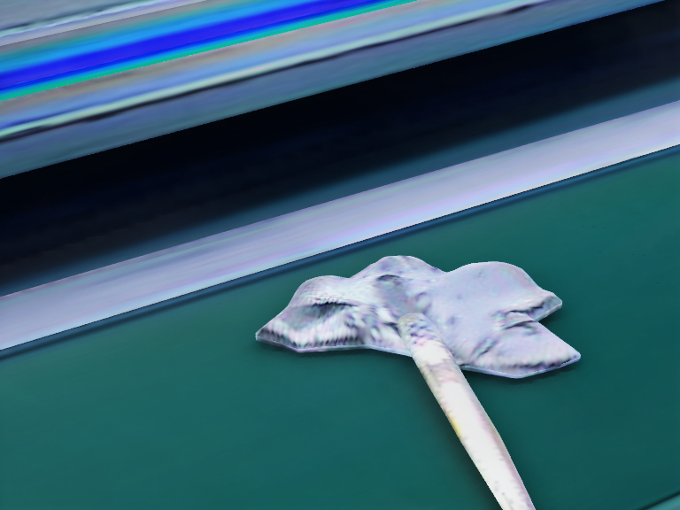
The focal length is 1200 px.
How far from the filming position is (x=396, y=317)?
1.189 feet

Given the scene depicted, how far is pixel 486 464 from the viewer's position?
0.30 metres

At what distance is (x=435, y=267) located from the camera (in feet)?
1.27

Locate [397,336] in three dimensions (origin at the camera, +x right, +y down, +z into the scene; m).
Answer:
(0.017, 0.024, 0.355)

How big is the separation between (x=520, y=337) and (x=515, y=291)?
1.04 inches

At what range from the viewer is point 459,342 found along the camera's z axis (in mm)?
349

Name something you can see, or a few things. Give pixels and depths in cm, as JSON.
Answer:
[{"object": "white stick", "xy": [484, 452], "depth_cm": 30.5}, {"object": "crumpled grey cloth", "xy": [479, 305], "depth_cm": 36.2}]

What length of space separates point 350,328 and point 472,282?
0.04 metres

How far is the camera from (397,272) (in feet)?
1.25

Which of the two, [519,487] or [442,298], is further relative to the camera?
[442,298]

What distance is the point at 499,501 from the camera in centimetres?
29.1

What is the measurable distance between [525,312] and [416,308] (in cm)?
3.3

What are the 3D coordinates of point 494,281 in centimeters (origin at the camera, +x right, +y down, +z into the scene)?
(4.8, 0.8, 36.9)

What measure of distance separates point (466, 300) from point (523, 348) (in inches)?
1.17

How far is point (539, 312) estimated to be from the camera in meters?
0.36

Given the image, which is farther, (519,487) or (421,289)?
(421,289)

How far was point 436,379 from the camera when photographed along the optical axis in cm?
33.1

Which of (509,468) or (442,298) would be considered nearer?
(509,468)
